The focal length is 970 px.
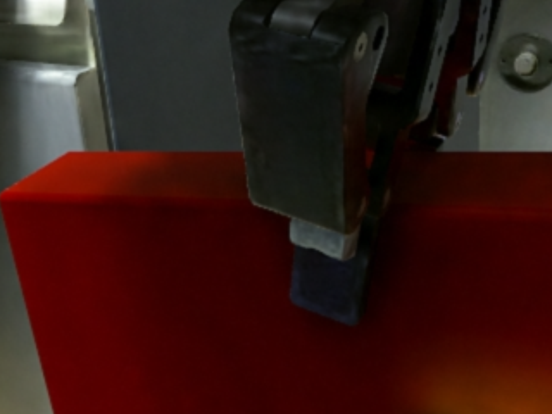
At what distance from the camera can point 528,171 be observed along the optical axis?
0.864ft

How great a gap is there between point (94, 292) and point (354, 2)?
16.0 centimetres

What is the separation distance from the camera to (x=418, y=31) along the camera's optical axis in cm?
23.2

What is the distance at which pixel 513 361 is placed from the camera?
0.856 feet

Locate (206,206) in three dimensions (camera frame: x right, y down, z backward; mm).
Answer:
(-21, 0, -289)

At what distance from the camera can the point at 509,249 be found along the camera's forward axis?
0.247 metres

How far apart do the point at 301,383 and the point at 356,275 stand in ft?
0.174

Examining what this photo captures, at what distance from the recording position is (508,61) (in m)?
1.212

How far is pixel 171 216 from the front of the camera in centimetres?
29.7

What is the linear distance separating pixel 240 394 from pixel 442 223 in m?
0.101

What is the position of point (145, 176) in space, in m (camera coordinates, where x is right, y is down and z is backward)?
(-0.043, -0.010, -0.319)

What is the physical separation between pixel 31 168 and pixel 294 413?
0.661 feet

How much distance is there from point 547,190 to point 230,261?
9.5 cm

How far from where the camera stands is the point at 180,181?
1.009 ft

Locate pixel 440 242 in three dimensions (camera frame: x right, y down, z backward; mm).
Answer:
(43, 9, -256)

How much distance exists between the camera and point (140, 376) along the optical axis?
33.7 cm

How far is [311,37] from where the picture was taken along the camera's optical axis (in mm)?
193
